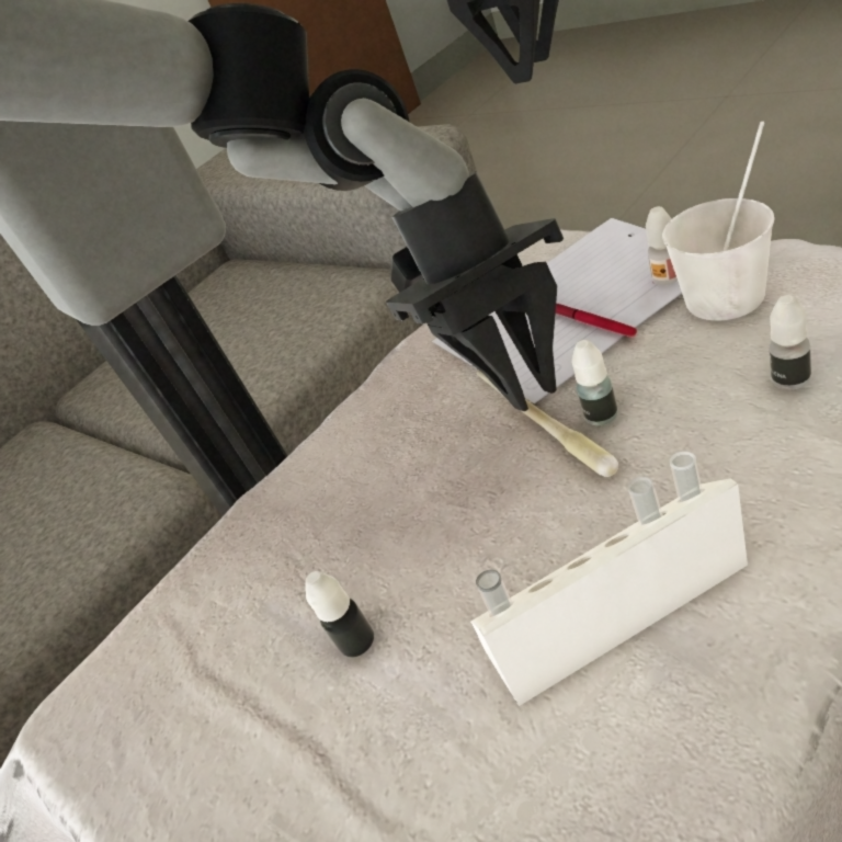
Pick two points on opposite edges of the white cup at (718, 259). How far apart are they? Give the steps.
Actual size ≈ 8.5 cm
Opposite edges: (718, 199), (718, 319)
Size in the image = 319 − 199 = 120 px
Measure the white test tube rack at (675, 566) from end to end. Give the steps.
Actual size ≈ 13.6 cm
Opposite edges: (493, 664), (742, 515)
Size in the image = √((742 − 493)² + (664 − 515)²) = 290 px
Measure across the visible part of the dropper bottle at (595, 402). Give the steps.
Actual size ≈ 2.2 cm
Opposite edges: (581, 407), (614, 397)
Size in the image = √((614 − 581)² + (407 − 397)²) = 34 px
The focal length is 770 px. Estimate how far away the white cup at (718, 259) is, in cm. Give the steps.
Depth = focal length × actual size / size in the image = 770 × 8.5 / 120 = 54.5 cm
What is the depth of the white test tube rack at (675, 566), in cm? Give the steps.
Depth = focal length × actual size / size in the image = 770 × 13.6 / 290 = 36.1 cm
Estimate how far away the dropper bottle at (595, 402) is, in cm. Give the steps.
Depth = focal length × actual size / size in the image = 770 × 2.2 / 34 = 49.8 cm
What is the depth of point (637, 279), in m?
0.598
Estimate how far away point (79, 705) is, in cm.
47.1
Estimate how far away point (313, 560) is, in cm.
49.5
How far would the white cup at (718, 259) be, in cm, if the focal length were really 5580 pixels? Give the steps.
Depth = focal length × actual size / size in the image = 5580 × 8.5 / 120 = 395.2 cm
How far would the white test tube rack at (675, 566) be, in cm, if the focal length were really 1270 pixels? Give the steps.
Depth = focal length × actual size / size in the image = 1270 × 13.6 / 290 = 59.6 cm
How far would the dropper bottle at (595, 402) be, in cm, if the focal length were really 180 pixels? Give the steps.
Depth = focal length × actual size / size in the image = 180 × 2.2 / 34 = 11.6 cm
